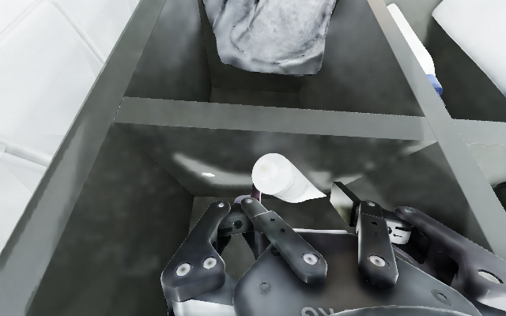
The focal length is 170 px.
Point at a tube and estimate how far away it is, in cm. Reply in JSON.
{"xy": [273, 173], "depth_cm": 10.8}
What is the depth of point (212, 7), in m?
0.220
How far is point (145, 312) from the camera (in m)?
0.140
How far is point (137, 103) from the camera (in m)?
0.100
